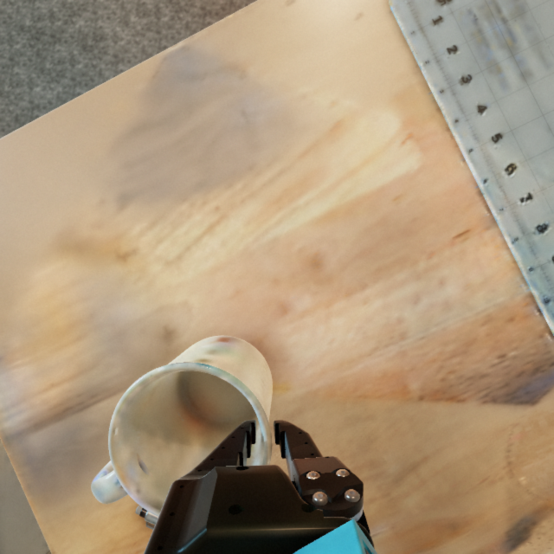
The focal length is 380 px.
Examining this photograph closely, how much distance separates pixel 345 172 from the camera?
297mm

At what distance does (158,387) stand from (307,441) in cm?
10.1

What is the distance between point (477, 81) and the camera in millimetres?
287

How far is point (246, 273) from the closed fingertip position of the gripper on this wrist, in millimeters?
133

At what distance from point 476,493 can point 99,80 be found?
4.711ft

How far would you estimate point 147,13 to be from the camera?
1216mm

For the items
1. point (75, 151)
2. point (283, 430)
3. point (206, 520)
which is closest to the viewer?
point (206, 520)

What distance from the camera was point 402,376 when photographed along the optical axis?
0.965ft

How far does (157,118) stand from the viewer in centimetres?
30.9

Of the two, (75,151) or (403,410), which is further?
(75,151)

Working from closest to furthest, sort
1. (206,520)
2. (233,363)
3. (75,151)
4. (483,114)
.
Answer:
(206,520) → (233,363) → (483,114) → (75,151)

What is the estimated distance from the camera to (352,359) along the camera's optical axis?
0.297 meters

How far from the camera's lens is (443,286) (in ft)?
0.957

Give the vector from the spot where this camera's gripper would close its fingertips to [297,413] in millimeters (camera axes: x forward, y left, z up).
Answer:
(97, -11, -29)

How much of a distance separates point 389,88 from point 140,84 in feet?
0.657

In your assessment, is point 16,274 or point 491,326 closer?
point 491,326

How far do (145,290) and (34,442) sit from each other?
0.526 feet

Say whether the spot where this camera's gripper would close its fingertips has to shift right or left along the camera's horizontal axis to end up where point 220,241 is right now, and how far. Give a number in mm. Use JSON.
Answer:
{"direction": "left", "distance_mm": 51}

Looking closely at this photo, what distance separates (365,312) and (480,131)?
0.536 ft

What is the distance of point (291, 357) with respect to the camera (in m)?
0.300

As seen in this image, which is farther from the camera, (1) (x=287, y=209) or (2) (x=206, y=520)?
(1) (x=287, y=209)

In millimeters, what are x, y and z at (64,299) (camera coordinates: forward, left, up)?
(315, 177, -19)

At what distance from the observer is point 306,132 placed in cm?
30.0

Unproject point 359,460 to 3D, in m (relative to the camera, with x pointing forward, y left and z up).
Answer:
(0.296, -0.065, -0.144)

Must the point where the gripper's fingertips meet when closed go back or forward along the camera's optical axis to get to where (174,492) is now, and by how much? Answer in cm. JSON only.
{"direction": "back", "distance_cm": 7.5}

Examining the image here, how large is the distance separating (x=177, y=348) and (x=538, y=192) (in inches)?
11.99

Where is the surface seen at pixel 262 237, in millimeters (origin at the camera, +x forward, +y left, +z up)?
(302, 11, 32)
